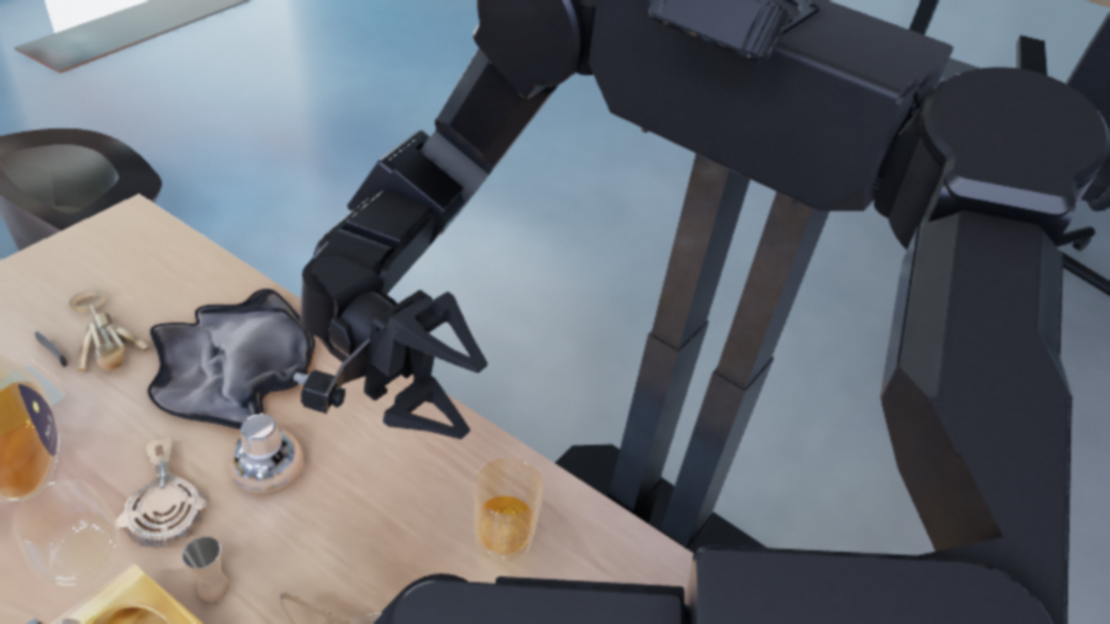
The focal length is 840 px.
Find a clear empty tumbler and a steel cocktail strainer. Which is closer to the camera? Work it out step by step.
Clear empty tumbler: pixel (71, 553), depth ~ 86.0 cm
Steel cocktail strainer: pixel (161, 503), depth ~ 96.5 cm
Compare the depths: 86.0 < 96.5
Closer: clear empty tumbler
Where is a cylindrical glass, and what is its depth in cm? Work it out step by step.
Position in the image: (496, 487)
Endpoints: (508, 458), (508, 561)
Size in the image = 561 - 458 = 103 px
True size ~ 12.2 cm
Distance = focal length * true size / size in the image = 840 * 12.2 / 103 = 99.5 cm
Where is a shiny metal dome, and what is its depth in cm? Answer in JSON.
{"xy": [275, 471], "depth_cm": 99.9}
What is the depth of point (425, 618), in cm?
43.1
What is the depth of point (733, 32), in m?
0.56
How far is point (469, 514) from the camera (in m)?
1.02
